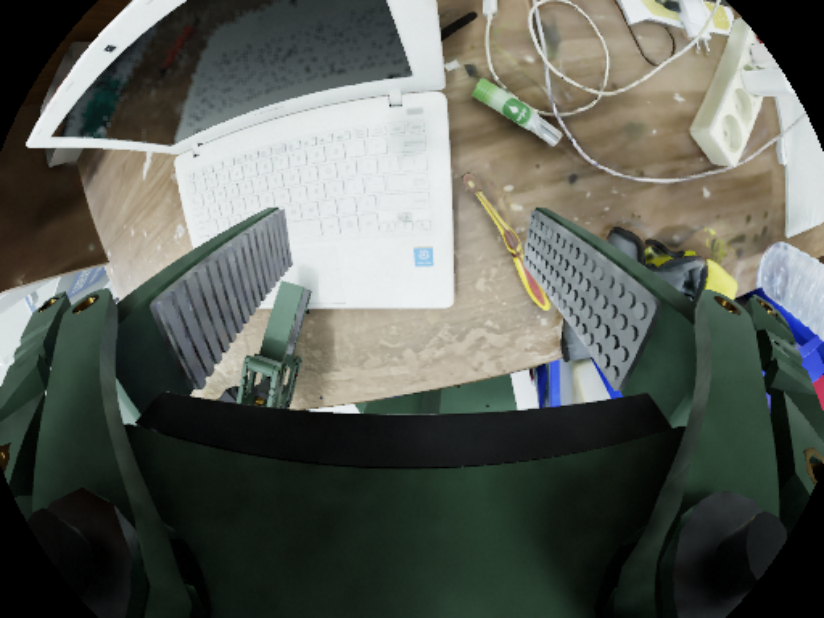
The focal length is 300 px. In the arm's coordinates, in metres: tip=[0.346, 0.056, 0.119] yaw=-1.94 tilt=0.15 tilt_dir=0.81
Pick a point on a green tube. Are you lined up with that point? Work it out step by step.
Green tube: pixel (491, 97)
Where the gripper would land: (431, 190)
Error right in the image ~ 0.047 m
Error up in the image ~ 0.084 m
Image right, in the arm's axes = (cos(yaw), sin(yaw)) = (cos(-1.94), sin(-1.94)) = (-0.361, -0.933)
Image up, in the arm's axes = (-sin(yaw), cos(yaw)) = (0.933, -0.361)
Move = error right * image right + error up * image up = 0.047 * (-0.361, -0.933) + 0.084 * (0.933, -0.361) = (0.061, -0.074) m
New position = tip + move = (0.346, 0.056) + (0.061, -0.074) = (0.407, -0.018) m
Length of the move = sqrt(0.061**2 + (-0.074)**2) = 0.096 m
Lined up (within 0.02 m)? 0.096 >= 0.02, so no
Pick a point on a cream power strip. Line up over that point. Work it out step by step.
Cream power strip: pixel (704, 129)
Where the gripper would land: (431, 190)
Error right in the image ~ 0.270 m
Error up in the image ~ 0.109 m
Image right, in the arm's axes = (cos(yaw), sin(yaw)) = (cos(-1.94), sin(-1.94)) = (-0.361, -0.933)
Image up, in the arm's axes = (-sin(yaw), cos(yaw)) = (0.933, -0.361)
Move = error right * image right + error up * image up = 0.270 * (-0.361, -0.933) + 0.109 * (0.933, -0.361) = (0.004, -0.291) m
New position = tip + move = (0.346, 0.056) + (0.004, -0.291) = (0.350, -0.235) m
Length of the move = sqrt(0.004**2 + (-0.291)**2) = 0.291 m
Lined up to begin with (within 0.02 m)? 0.291 >= 0.02, so no
